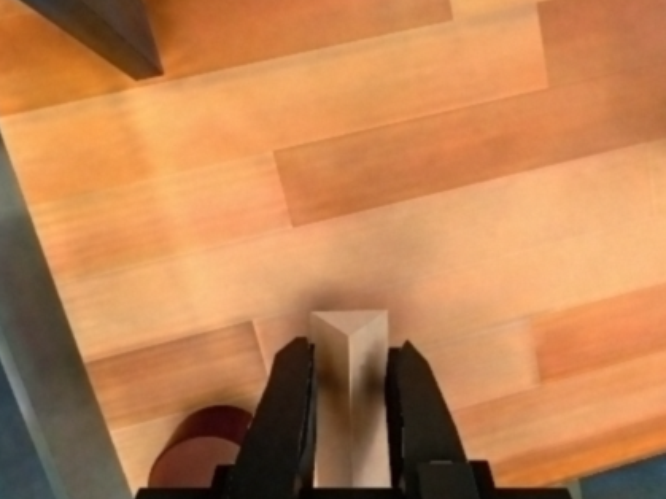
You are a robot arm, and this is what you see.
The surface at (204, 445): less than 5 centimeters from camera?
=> no
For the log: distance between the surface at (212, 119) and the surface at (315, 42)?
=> 4.6 centimeters
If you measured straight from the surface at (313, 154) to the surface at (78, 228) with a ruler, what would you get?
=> 8.8 centimeters
